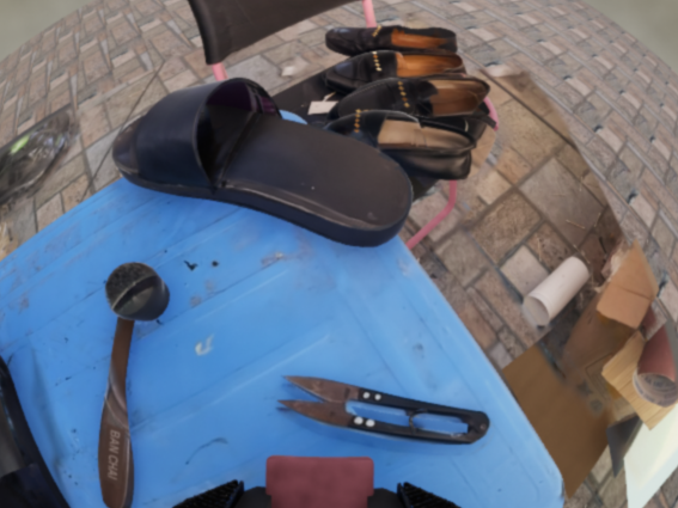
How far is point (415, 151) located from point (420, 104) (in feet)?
0.378

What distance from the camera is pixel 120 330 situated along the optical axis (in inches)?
8.12

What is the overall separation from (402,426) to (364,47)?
69.1 centimetres

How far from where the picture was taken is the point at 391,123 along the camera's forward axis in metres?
0.435

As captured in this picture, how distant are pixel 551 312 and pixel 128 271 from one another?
32.12 inches

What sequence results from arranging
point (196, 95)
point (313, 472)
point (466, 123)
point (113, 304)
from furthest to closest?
point (466, 123) > point (196, 95) > point (113, 304) > point (313, 472)

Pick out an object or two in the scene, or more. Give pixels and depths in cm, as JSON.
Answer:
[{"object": "white roll", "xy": [556, 294], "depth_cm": 69.5}, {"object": "maroon sanding block", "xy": [297, 496], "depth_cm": 13.2}, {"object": "thread snips", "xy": [340, 405], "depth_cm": 19.9}, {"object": "black slide sandal", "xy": [187, 153], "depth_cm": 22.2}, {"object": "brown shoe brush", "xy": [133, 283], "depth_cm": 20.1}]

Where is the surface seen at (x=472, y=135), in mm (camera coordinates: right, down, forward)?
(213, -187, 491)

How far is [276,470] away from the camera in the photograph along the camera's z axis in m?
0.138

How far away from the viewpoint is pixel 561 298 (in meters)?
0.698

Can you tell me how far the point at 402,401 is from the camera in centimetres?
20.1

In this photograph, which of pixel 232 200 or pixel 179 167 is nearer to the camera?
pixel 179 167

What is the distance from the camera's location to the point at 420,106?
0.494 metres

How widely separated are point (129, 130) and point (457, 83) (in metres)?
0.539

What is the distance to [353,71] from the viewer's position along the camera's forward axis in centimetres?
57.8

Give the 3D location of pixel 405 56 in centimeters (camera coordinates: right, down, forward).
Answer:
(14.3, -41.2, 62.5)

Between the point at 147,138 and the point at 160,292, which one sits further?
the point at 147,138

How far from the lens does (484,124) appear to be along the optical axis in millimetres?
467
